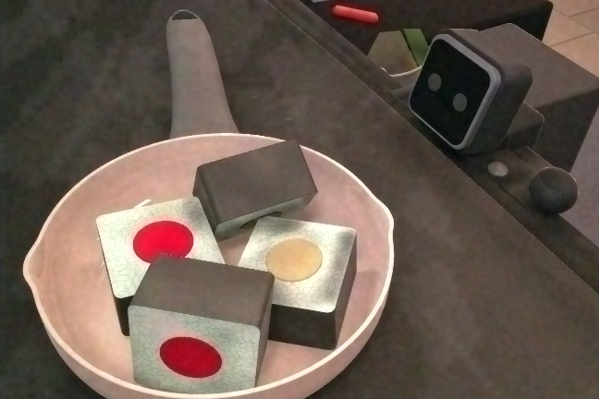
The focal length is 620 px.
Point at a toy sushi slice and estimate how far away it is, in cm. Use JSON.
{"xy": [200, 351], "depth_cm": 17.8}
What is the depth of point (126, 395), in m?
0.17
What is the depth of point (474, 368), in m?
0.21
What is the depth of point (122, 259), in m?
0.20
